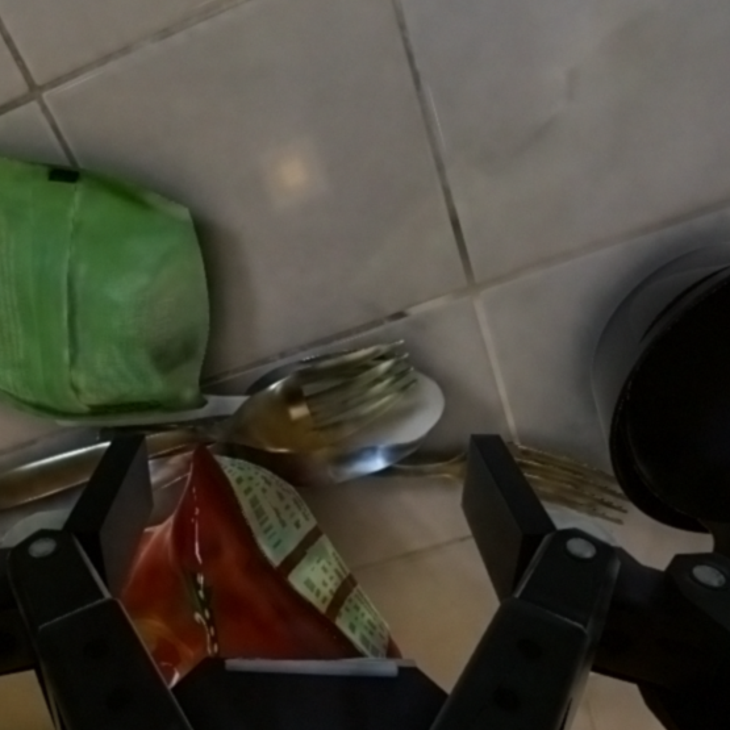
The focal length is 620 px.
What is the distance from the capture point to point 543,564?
0.104 m

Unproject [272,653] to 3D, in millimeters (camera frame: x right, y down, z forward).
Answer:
(-32, 96, 201)

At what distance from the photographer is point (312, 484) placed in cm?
23.9

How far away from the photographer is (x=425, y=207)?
212mm

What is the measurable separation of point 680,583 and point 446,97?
0.152m

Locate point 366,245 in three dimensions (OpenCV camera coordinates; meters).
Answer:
(-0.002, -0.041, 0.215)

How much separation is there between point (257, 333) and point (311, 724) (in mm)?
163

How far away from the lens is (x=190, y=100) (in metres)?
0.189

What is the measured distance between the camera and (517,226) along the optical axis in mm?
218

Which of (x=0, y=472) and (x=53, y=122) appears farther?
(x=0, y=472)

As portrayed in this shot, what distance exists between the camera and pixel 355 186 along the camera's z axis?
0.676ft

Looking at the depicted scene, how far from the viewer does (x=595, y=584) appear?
0.101m

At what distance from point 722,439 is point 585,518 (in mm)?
150

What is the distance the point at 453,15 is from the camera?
0.187m

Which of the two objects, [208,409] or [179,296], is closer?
[179,296]

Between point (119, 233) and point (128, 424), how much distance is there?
0.078m
